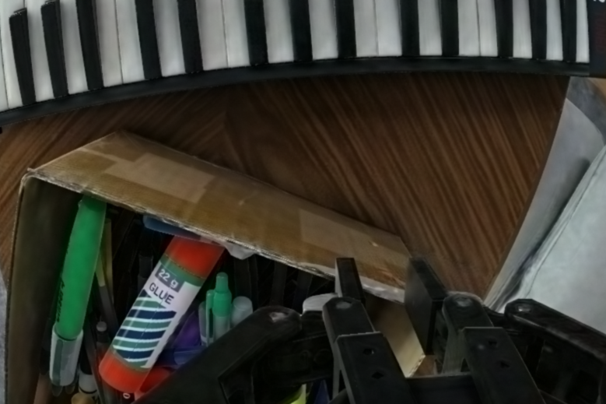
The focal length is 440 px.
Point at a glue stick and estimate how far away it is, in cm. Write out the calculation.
Pixel: (158, 311)
Endpoints: (137, 298), (178, 323)
Size in pixels = sqrt((178 - 137)^2 + (323 - 298)^2) = 48 px
Actual size ≈ 2.5 cm
Depth = focal length * actual size / size in pixels = 440 * 2.5 / 48 = 22.9 cm
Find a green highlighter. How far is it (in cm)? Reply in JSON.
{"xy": [75, 303], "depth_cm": 20.3}
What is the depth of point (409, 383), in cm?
9.2
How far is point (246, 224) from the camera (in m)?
0.19
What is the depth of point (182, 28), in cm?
19.7
